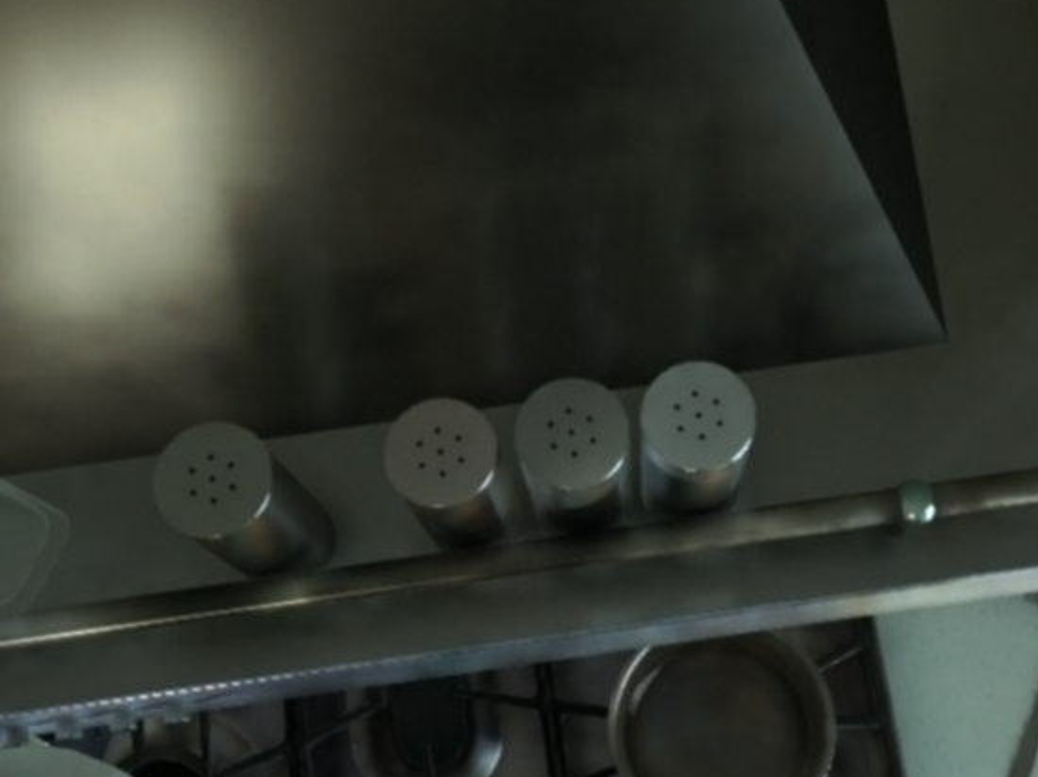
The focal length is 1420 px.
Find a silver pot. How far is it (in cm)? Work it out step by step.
Location: (750, 694)
Opposite edges: (611, 755), (835, 723)
Apparent span = sqrt((835 - 611)^2 + (755 - 723)^2) = 226 px
Real span: about 17.2 cm
Distance from the camera = focal length * real span / apparent span = 1420 * 17.2 / 226 = 108.1 cm
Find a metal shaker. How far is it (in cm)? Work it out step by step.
Location: (691, 423)
Opposite edges: (641, 441), (750, 441)
Apparent span = 750 - 641 = 109 px
Real span: about 2.9 cm
Distance from the camera = focal length * real span / apparent span = 1420 * 2.9 / 109 = 37.8 cm
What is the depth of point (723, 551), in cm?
44.8
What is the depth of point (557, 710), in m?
1.193
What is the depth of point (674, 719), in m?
1.184
